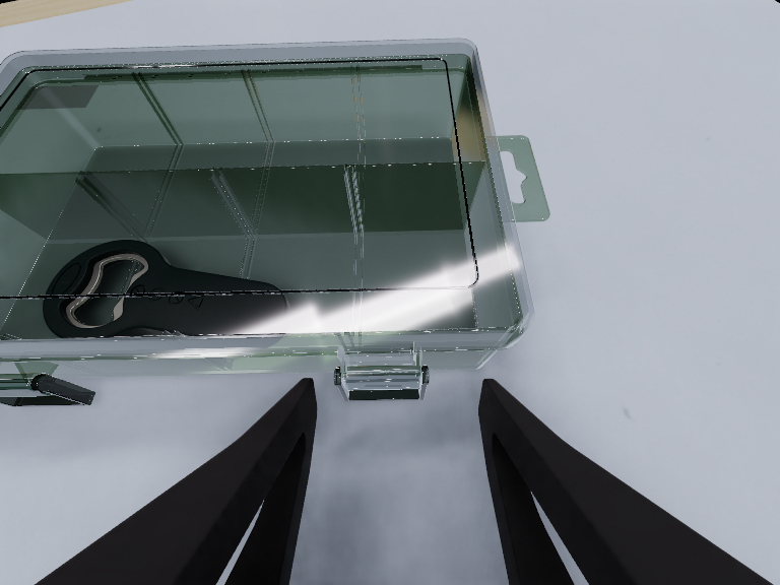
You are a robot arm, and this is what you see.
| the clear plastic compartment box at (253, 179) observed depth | 0.117 metres |
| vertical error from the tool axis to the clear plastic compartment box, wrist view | 0.053 metres up |
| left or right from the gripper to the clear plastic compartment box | left |
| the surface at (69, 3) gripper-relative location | 0.280 metres left, 0.138 metres up, 0.313 metres forward |
